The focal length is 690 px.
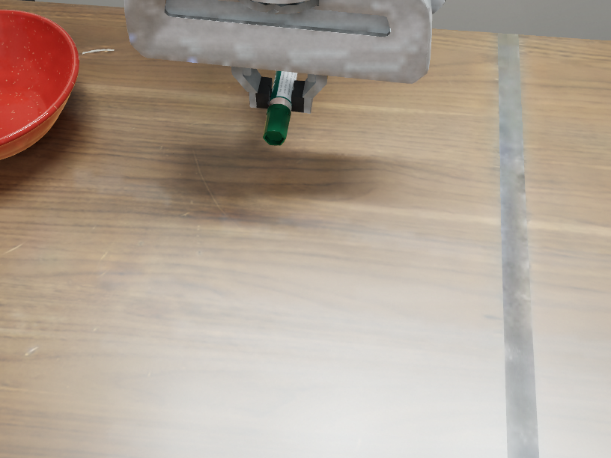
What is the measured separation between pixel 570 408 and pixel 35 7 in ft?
1.953

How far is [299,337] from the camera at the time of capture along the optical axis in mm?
469

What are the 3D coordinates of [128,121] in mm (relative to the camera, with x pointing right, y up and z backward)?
(-150, 91, -588)

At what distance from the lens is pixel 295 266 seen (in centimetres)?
50.2

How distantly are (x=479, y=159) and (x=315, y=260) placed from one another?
0.533ft

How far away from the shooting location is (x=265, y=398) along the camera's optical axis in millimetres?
445

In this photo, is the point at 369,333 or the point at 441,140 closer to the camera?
the point at 369,333

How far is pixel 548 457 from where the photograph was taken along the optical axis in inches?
16.53

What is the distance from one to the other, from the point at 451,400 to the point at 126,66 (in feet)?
1.332

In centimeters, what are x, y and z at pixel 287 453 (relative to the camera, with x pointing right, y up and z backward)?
(-1.1, -13.7, -42.5)

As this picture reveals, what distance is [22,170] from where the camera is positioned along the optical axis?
22.03 inches

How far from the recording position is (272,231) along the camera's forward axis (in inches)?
20.46

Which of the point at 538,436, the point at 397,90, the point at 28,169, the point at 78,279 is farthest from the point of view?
the point at 397,90

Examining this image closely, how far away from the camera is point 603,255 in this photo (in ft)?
1.643

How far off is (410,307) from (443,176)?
12.2 centimetres

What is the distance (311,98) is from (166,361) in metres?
0.209

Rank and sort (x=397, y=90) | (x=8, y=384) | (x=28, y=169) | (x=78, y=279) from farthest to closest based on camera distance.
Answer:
(x=397, y=90) > (x=28, y=169) > (x=78, y=279) > (x=8, y=384)

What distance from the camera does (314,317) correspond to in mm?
478

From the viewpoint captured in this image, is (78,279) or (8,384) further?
(78,279)

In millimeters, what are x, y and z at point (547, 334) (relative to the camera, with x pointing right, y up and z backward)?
(163, -71, -466)

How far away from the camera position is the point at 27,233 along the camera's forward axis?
52.4 cm

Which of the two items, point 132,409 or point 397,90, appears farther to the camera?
point 397,90

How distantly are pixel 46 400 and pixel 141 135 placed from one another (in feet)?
0.757
